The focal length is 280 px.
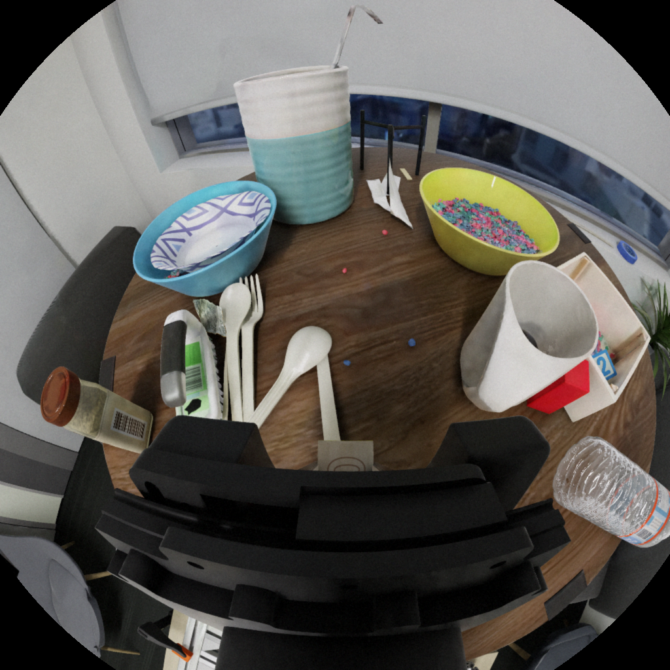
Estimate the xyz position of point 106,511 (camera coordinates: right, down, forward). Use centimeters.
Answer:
(-4.0, 3.1, 2.9)

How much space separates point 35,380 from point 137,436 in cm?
115.8

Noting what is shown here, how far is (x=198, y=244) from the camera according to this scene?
0.30 meters

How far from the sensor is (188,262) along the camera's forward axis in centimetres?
28.4

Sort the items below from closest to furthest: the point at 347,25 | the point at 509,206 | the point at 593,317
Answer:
1. the point at 593,317
2. the point at 347,25
3. the point at 509,206

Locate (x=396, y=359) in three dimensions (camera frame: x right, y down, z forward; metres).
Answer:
(0.054, 0.022, 0.237)

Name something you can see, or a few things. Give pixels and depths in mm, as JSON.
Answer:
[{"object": "white mug", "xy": [557, 333], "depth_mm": 173}, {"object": "blue bowl", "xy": [197, 281], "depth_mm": 232}, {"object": "yellow bowl", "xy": [430, 193], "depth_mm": 293}, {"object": "spoon", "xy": [235, 299], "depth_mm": 273}, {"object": "scrub brush", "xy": [193, 387], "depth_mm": 205}, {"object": "plastic water bottle", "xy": [578, 484], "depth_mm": 124}]

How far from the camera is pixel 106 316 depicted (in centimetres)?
93.5

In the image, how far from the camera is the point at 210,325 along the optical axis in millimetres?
255

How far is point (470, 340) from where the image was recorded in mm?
204

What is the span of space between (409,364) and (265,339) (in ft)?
0.44

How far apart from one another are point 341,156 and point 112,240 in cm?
126.3

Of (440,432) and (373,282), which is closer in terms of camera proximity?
(440,432)

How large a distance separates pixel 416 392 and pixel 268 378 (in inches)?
5.02

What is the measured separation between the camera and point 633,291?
619 millimetres

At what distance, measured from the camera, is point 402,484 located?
0.03m

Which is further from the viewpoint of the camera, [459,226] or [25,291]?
[25,291]

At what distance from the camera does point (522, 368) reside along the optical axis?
0.427 ft
